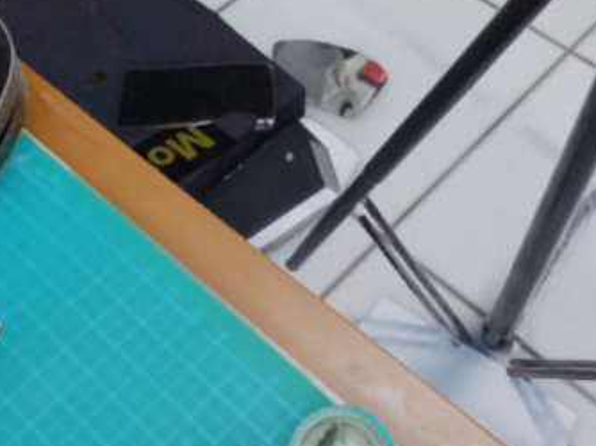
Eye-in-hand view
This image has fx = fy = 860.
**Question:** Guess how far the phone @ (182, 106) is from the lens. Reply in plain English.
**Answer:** Estimated at 75.8 cm.

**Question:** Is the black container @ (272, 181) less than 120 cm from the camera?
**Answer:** yes

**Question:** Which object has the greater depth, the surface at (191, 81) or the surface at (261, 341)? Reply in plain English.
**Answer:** It would be the surface at (191, 81).

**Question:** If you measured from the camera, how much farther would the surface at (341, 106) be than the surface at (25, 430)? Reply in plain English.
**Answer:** by 58.6 cm

